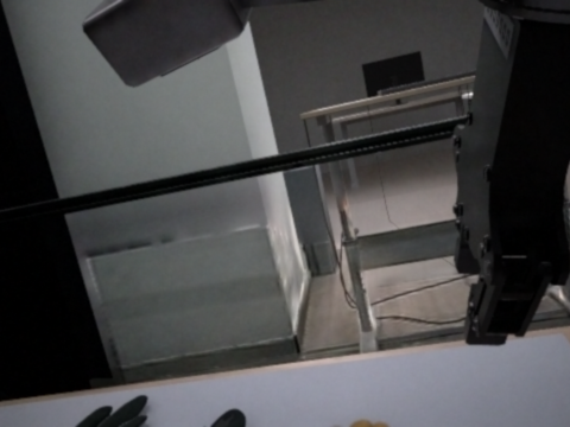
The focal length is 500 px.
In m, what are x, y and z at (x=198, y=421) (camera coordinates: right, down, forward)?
(-0.082, 0.200, 0.477)

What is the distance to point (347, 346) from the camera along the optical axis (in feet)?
6.10

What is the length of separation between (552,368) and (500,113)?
14.34 inches

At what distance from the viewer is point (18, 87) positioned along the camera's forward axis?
1.69 metres

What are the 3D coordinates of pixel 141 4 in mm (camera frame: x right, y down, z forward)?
(-40, -59, 141)

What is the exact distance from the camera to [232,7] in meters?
0.14

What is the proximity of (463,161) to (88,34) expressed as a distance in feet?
0.50

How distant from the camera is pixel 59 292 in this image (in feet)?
4.44

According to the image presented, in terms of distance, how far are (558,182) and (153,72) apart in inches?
5.47

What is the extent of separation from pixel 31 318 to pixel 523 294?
4.812ft

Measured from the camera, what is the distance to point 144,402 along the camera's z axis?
51.5 centimetres

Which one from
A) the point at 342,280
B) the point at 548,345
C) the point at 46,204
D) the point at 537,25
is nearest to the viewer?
the point at 537,25

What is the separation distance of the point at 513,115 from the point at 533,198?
0.03 metres

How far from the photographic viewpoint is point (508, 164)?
0.17 metres

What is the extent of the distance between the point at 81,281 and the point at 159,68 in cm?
182.8

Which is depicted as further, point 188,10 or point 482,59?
point 482,59

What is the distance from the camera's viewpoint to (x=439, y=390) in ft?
1.43

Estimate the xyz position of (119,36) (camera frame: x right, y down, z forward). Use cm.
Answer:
(-4.9, -5.2, 14.7)

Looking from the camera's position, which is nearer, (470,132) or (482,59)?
(482,59)

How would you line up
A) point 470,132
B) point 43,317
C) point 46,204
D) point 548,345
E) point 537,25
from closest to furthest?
point 537,25 → point 470,132 → point 548,345 → point 46,204 → point 43,317

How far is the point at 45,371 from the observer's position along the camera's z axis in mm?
1425

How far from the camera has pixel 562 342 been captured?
1.527ft

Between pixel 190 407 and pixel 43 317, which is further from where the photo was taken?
pixel 43 317
